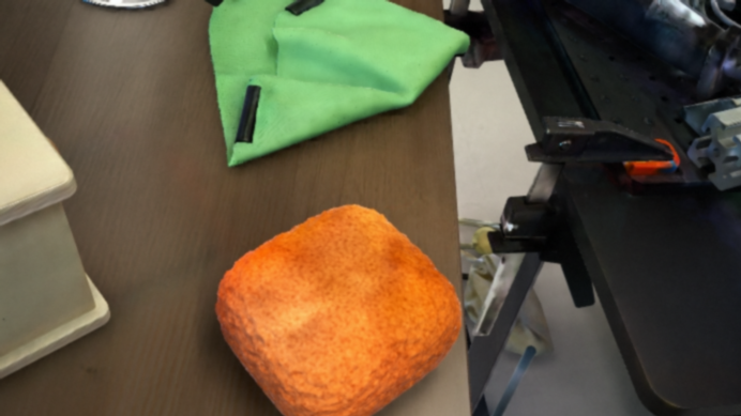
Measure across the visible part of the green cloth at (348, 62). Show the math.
Actual size ≈ 19.6 cm
Opposite edges: (216, 85), (469, 42)
Apparent size = sqrt((469 - 216)^2 + (85 - 42)^2) = 257 px
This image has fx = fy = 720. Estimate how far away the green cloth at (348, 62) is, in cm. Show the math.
Distance from the camera = focal length * actual size / apparent size = 720 * 19.6 / 257 = 54.9 cm
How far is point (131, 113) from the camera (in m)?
0.488
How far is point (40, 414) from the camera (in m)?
0.347
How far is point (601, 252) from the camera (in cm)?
46.0
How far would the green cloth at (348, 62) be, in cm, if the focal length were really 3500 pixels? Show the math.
Distance from the camera = focal length * actual size / apparent size = 3500 * 19.6 / 257 = 266.9 cm
